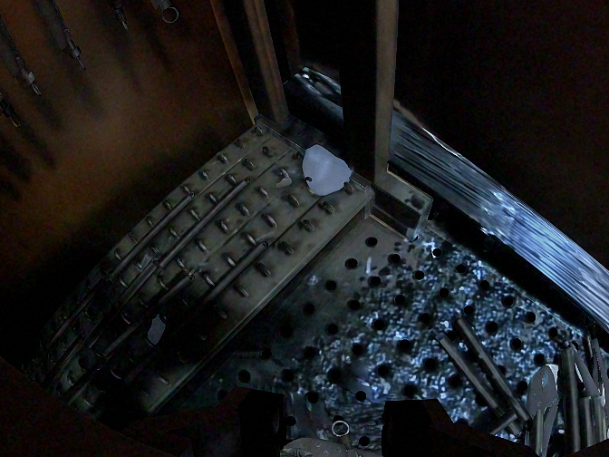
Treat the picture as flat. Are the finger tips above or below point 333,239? In the picture, the finger tips are below point 333,239.
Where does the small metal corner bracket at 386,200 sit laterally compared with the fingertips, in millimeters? It's 61 mm right.
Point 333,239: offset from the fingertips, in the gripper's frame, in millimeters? It's 24 mm left, 72 mm up and 419 mm forward in the gripper's frame.
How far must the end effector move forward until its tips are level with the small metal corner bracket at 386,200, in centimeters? That'd be 38.5 cm.
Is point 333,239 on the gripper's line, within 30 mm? No.
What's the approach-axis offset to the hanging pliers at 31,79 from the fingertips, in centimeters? About 8.4 cm along the axis.
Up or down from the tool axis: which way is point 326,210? The gripper should go up.
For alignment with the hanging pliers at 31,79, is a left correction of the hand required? Yes.
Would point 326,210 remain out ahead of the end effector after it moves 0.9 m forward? No.
